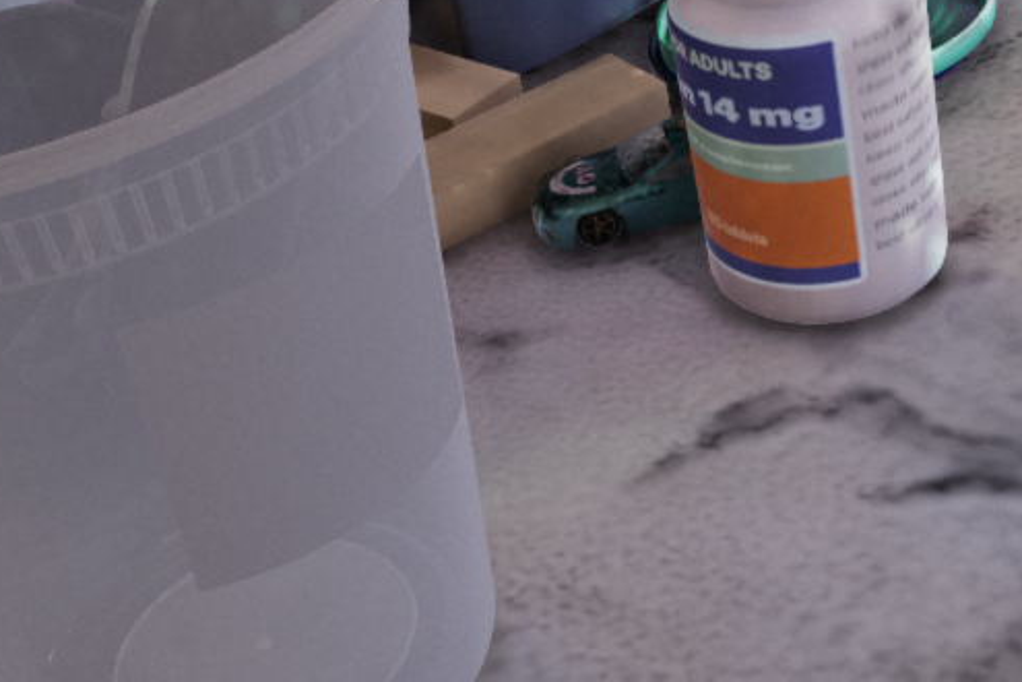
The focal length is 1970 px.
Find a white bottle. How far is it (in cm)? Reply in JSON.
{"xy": [810, 79], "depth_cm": 38.4}
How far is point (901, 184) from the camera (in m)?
0.404
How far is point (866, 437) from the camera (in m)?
0.389
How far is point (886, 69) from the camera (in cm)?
38.9
